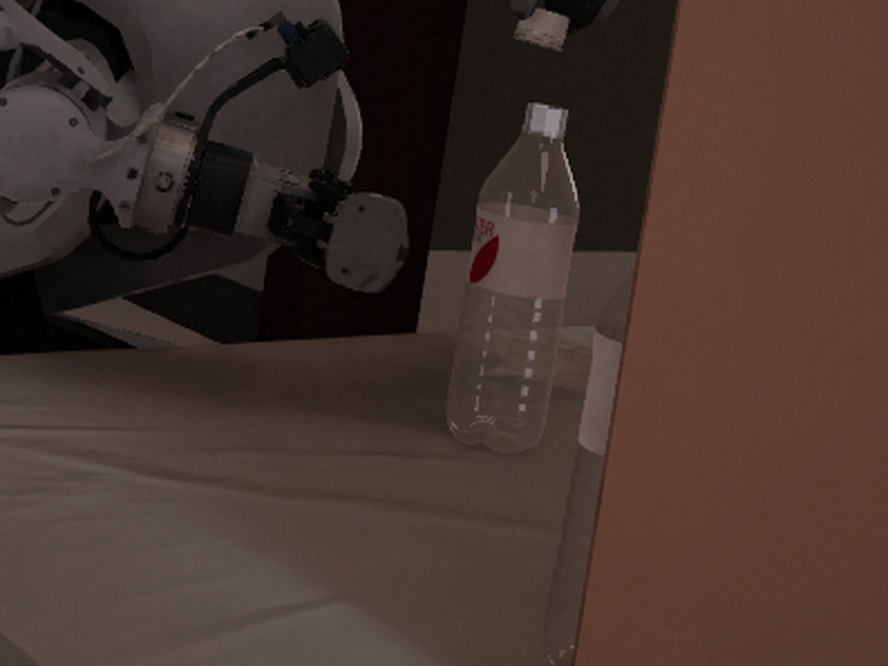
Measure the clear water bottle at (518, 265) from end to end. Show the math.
Actual size ~ 22.3 cm
Endpoints: (490, 448), (544, 105)
Apparent size = sqrt((544 - 490)**2 + (448 - 105)**2) = 347 px
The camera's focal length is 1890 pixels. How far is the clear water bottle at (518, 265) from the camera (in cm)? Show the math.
Depth = focal length * actual size / apparent size = 1890 * 22.3 / 347 = 121.5 cm
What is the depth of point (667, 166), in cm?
77.4
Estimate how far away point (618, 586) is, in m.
0.80
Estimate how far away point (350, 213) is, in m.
1.15
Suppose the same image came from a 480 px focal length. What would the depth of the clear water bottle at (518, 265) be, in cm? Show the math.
Depth = focal length * actual size / apparent size = 480 * 22.3 / 347 = 30.8 cm
